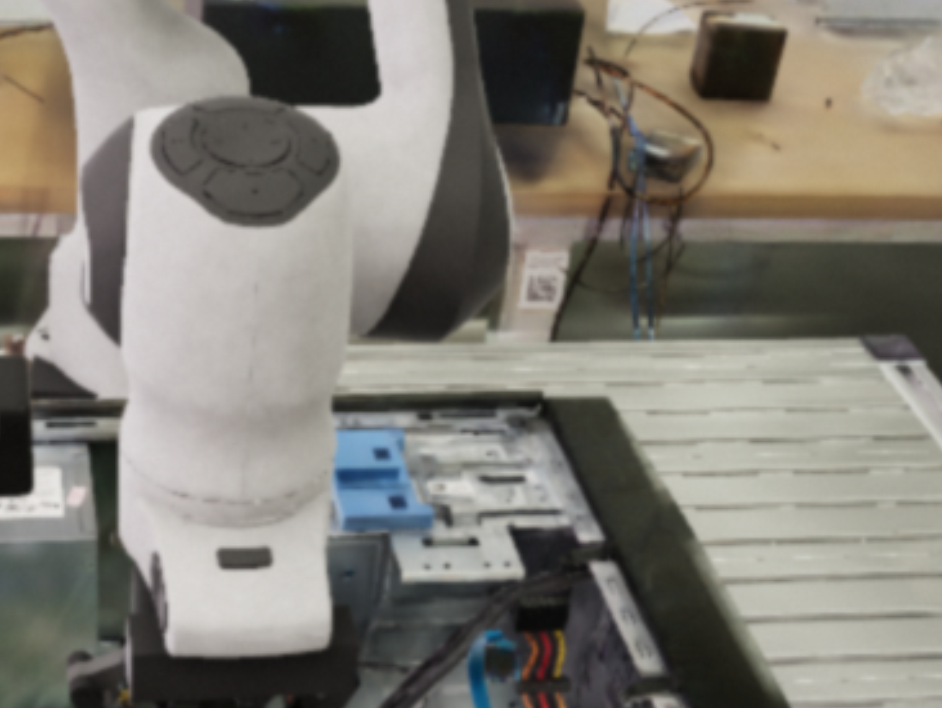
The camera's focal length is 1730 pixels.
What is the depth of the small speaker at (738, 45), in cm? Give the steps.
Physical span ≈ 8.7 cm
Endpoints: (727, 100), (746, 13)
Apparent span = sqrt((746 - 727)^2 + (100 - 13)^2) = 89 px
Depth = focal length * physical span / apparent span = 1730 * 8.7 / 89 = 169.1 cm
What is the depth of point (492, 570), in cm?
83.5
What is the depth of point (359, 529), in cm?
85.0
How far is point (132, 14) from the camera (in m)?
1.032
